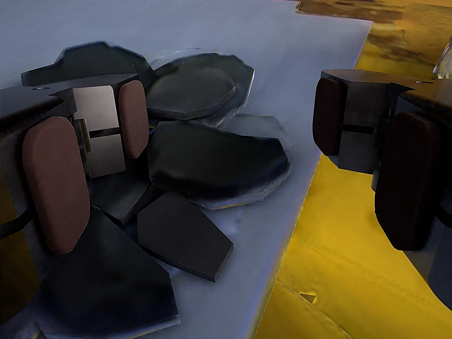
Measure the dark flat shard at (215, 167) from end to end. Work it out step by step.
True size ≈ 6.6 cm
Endpoints: (147, 152), (282, 182)
Size in pixels = √((282 - 147)² + (182 - 152)²) = 138 px
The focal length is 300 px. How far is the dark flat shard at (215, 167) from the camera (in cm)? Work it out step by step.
Depth = focal length × true size / size in pixels = 300 × 6.6 / 138 = 14.3 cm
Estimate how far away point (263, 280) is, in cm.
11.5
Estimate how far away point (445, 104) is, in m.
0.061
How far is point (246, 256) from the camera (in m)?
0.122
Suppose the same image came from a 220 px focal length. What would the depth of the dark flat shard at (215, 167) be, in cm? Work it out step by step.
Depth = focal length × true size / size in pixels = 220 × 6.6 / 138 = 10.5 cm
